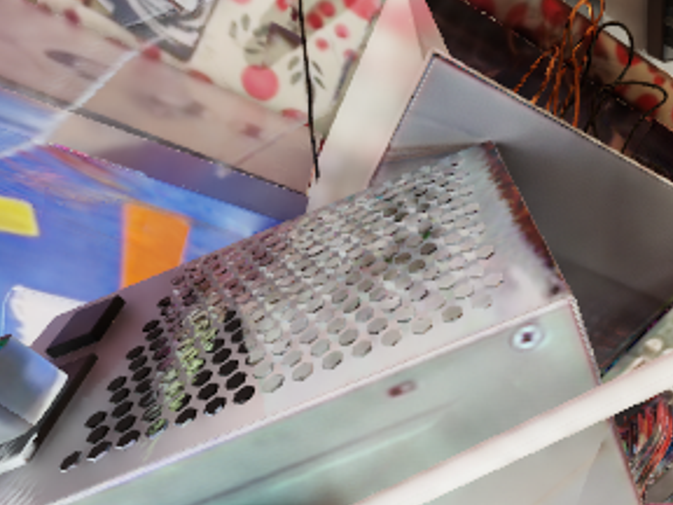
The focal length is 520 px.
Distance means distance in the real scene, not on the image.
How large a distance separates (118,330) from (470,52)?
0.43 meters

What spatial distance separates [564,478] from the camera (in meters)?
0.10

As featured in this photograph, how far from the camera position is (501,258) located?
0.10 m

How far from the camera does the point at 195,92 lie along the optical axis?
20.82 inches

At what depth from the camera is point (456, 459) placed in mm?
80

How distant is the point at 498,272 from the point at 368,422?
0.04 m

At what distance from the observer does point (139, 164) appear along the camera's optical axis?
15.99 inches

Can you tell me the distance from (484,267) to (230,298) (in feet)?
0.23

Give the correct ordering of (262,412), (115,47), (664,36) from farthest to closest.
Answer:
(664,36) → (115,47) → (262,412)

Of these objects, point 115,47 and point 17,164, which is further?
point 115,47

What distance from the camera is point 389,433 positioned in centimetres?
9.7

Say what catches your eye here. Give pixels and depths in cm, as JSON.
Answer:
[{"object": "dark grey computer case", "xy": [440, 75], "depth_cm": 14.4}]

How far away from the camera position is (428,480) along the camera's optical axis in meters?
0.08

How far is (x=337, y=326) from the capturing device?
109mm

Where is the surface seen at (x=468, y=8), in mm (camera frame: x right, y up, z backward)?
(133, 221, -476)

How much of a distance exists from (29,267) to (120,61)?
0.19 metres

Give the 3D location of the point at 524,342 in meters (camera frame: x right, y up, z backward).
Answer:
(0.034, -0.016, -0.084)
